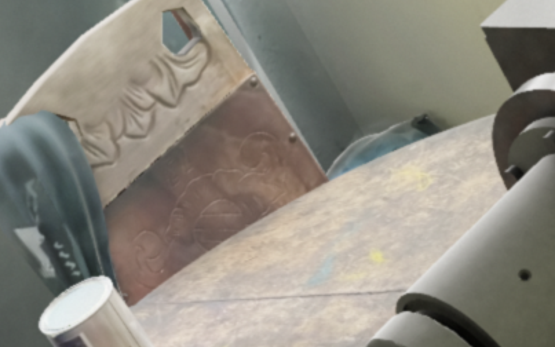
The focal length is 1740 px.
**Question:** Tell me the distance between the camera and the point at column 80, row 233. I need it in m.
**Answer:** 2.39

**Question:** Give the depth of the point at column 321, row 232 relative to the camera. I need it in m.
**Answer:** 2.22

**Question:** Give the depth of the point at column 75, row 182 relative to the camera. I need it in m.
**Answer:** 2.37

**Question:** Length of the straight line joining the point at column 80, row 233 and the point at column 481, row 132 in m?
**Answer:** 0.57

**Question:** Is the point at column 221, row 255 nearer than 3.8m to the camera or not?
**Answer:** Yes.

